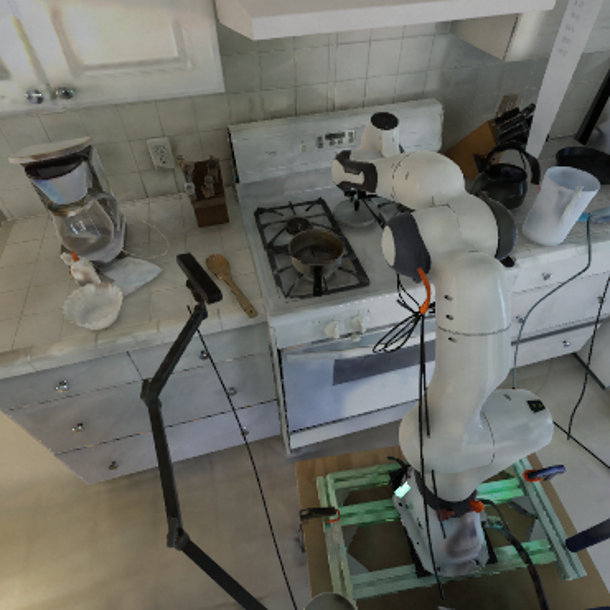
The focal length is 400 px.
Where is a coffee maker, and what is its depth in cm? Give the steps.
Location: (51, 160)
Opposite edges: (33, 185), (100, 162)
Size in the image = √((100 - 33)² + (185 - 162)²) = 71 px
Real size ≈ 18.3 cm
Distance = focal length · real size / size in the image = 400 · 18.3 / 71 = 103.1 cm
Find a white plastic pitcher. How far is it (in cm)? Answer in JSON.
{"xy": [553, 218], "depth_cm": 120.0}
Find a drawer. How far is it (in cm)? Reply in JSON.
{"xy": [121, 457], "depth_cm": 145.5}
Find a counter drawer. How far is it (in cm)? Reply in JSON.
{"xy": [61, 434], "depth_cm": 125.8}
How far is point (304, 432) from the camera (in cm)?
154.7
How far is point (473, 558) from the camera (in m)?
0.825
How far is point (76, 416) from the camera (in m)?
1.212
